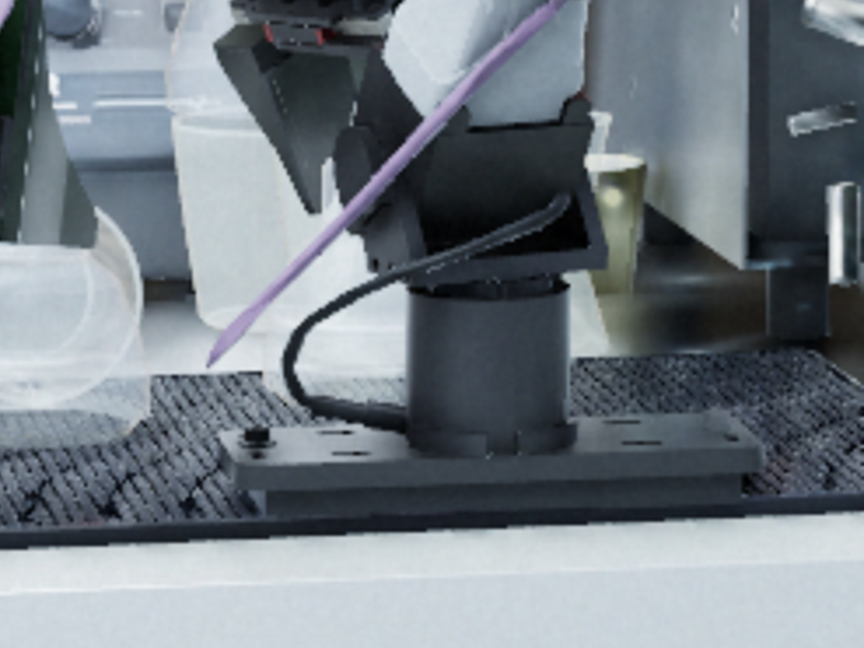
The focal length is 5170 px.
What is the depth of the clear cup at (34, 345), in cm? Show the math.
True size ≈ 7.4 cm
Opposite edges: (34, 262), (34, 448)
Size in pixels = 448 − 262 = 186 px
Depth = focal length × true size ÷ size in pixels = 5170 × 7.4 ÷ 186 = 205.7 cm
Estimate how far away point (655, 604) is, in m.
1.873
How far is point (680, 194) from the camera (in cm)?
238.8
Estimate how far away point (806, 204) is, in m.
2.310
